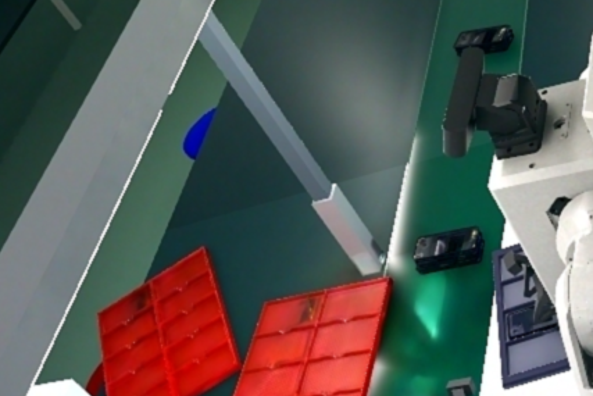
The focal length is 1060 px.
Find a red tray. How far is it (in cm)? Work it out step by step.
Location: (159, 350)
Edge pixels: (105, 380), (224, 306)
Size in the image = sqrt((224 - 105)**2 + (380 - 306)**2) = 140 px
Actual size ~ 36.4 cm
Depth = focal length * actual size / size in the image = 1060 * 36.4 / 140 = 275.6 cm
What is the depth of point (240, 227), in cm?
293.7
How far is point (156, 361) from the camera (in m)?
2.673
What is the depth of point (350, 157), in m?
2.931
